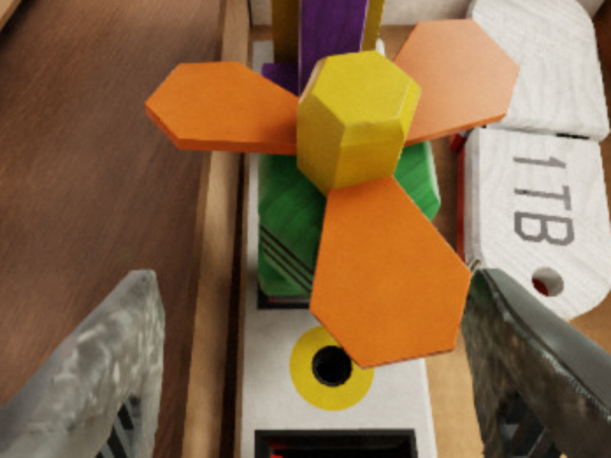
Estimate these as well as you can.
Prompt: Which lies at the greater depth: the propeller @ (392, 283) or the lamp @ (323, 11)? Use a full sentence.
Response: Of the propeller @ (392, 283) and the lamp @ (323, 11), the one with the larger depth is the lamp.

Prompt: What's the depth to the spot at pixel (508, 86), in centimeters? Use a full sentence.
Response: In this image, the depth of the spot at pixel (508, 86) is roughly 10.0cm.

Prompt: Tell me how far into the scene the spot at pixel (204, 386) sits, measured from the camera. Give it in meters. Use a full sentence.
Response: In camera coordinates, the spot at pixel (204, 386) has a depth of 0.134m.

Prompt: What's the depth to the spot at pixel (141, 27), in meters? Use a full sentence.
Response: The distance between the lens and the spot at pixel (141, 27) is 0.244m.

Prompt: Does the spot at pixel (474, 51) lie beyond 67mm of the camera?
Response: Yes.

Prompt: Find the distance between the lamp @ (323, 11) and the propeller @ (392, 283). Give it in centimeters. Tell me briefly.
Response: distance from the lamp @ (323, 11) to the propeller @ (392, 283) is roughly 7.3cm

